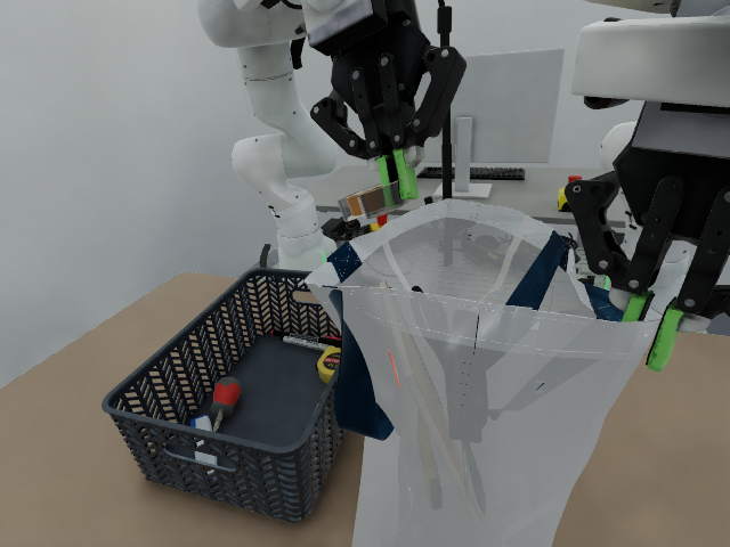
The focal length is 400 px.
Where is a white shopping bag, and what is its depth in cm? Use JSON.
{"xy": [508, 455], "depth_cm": 23.0}
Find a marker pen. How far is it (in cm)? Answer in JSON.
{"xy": [307, 337], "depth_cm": 65.0}
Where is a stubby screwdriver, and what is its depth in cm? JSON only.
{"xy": [221, 400], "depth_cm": 51.7}
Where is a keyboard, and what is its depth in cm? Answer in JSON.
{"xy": [484, 173], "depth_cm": 159.3}
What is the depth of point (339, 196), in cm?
152.8
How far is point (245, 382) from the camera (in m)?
0.589
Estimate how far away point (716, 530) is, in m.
0.367
